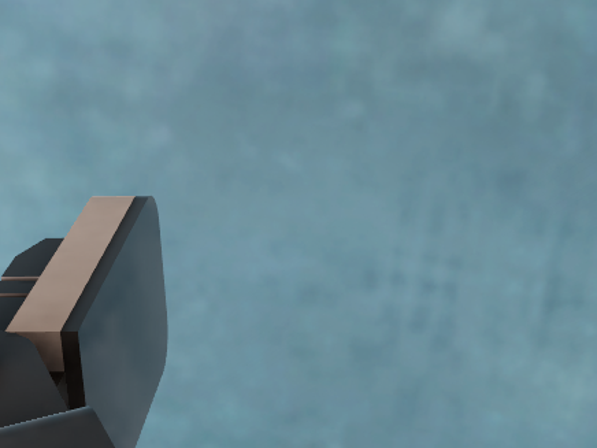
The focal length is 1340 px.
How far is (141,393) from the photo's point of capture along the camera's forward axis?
149 millimetres

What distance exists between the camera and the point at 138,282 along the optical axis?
14.7 centimetres

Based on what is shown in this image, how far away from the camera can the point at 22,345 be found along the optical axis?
118mm

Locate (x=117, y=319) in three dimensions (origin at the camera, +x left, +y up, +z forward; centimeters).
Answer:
(1.8, -1.0, 13.7)

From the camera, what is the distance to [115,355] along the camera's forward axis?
0.448 ft

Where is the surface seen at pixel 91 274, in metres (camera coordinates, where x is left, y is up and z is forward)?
(0.020, -0.005, 0.133)

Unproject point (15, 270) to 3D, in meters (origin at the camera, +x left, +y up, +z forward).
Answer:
(0.030, -0.005, 0.145)

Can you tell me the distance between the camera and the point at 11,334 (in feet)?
0.393

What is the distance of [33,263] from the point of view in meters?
0.147

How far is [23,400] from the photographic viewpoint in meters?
0.109

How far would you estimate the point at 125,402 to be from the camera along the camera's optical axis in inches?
5.54

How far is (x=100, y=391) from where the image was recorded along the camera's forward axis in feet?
0.428
